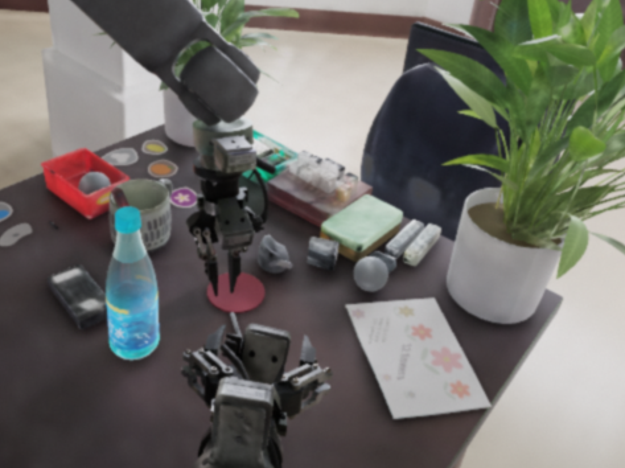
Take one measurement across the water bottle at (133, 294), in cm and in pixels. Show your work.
Actual size: about 6.4 cm
Edge pixels: (105, 297), (157, 292)
Size in the image = sqrt((157 - 105)^2 + (297 - 292)^2) = 52 px
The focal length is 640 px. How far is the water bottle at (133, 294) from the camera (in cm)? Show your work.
Distance from the camera = focal length * actual size / size in the image = 640 * 6.4 / 52 = 78.8 cm
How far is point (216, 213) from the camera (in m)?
0.817
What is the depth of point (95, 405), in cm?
80.7
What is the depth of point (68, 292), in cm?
94.5
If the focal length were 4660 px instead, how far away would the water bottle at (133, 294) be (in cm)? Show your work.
Distance from the camera = focal length * actual size / size in the image = 4660 * 6.4 / 52 = 573.5 cm
